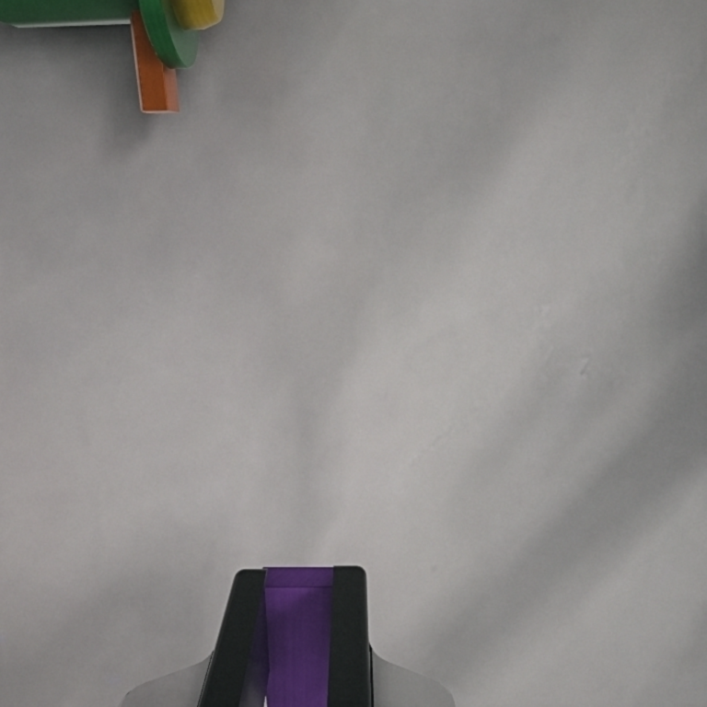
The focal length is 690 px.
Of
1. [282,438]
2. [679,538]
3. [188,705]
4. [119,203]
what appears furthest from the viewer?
[679,538]

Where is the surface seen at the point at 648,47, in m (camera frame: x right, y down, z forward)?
(0.080, -0.083, 0.186)

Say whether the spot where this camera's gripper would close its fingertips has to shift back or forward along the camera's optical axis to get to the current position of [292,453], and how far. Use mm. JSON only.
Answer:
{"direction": "forward", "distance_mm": 50}

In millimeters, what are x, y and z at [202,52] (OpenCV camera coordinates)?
(-34, -67, 153)

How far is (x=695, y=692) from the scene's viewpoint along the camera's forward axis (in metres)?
0.268

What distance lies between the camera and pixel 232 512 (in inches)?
7.36

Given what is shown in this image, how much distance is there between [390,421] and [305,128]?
0.082 metres

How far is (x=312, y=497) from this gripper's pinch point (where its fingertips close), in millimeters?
57

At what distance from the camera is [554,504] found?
22.0 centimetres

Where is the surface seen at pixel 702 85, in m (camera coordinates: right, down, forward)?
(0.099, -0.076, 0.194)

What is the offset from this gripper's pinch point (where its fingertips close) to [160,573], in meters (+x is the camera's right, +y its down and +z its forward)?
(-0.042, 0.008, 0.049)

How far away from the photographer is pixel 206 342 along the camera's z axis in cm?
17.2

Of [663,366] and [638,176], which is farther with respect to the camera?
[663,366]

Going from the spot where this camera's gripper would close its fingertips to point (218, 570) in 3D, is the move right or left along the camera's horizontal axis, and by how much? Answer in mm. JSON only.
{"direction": "left", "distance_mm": 27}

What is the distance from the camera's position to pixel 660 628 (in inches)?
9.91

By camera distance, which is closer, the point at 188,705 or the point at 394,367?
the point at 188,705

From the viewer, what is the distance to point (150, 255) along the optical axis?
16.2 cm

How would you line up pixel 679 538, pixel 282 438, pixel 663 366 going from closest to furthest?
pixel 282 438 < pixel 663 366 < pixel 679 538

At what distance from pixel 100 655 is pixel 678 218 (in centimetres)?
20.7

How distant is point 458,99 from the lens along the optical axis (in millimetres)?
174

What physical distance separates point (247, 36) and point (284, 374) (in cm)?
8.1

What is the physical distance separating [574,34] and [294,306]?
0.102 metres

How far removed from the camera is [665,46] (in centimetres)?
18.7

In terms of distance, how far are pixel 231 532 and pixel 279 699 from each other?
5.7 cm

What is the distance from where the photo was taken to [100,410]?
16.9 cm

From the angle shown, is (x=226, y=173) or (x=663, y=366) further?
(x=663, y=366)

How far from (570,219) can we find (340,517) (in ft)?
0.351
